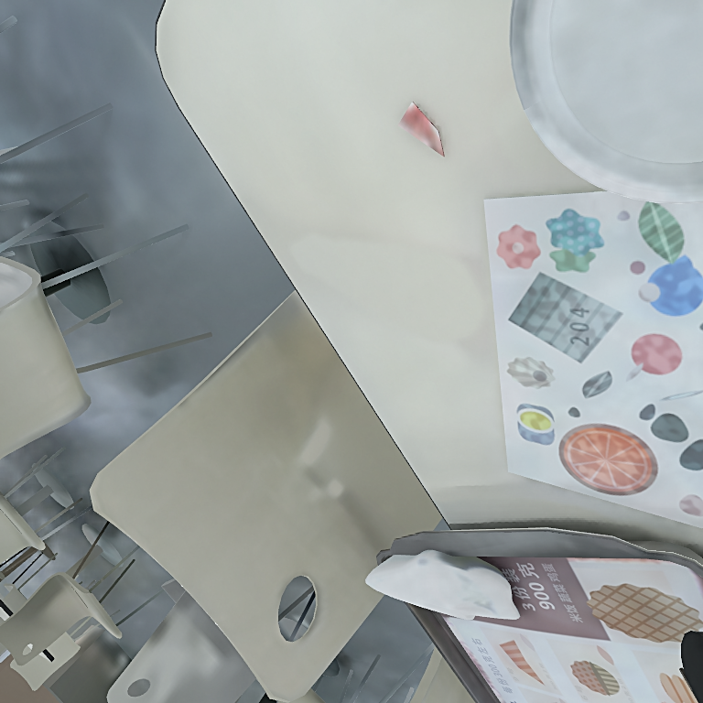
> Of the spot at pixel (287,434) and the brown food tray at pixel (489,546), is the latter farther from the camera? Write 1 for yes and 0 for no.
0
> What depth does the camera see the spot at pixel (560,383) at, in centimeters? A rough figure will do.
34 cm
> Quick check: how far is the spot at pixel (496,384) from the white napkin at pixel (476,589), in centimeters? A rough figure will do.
19 cm
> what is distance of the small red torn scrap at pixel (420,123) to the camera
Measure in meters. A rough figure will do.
0.30 m
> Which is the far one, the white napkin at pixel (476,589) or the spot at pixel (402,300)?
the white napkin at pixel (476,589)
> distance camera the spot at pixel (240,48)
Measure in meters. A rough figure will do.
0.33 m
